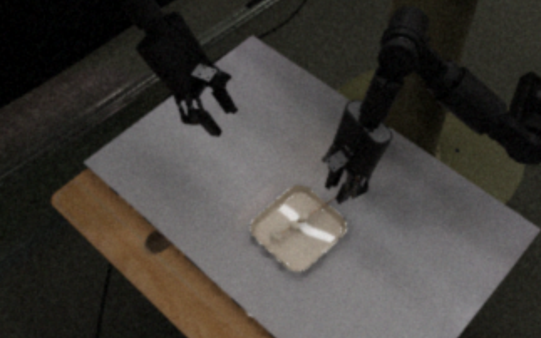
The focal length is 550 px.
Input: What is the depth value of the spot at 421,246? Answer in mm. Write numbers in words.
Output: One thousand twenty-one millimetres.
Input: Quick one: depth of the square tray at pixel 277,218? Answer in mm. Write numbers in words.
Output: One thousand eighty-three millimetres.
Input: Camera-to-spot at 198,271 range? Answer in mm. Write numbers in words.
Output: One thousand sixty-six millimetres.
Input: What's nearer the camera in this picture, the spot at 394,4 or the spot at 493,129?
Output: The spot at 493,129.
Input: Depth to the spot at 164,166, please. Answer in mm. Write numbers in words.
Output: One thousand one hundred eighty-one millimetres.
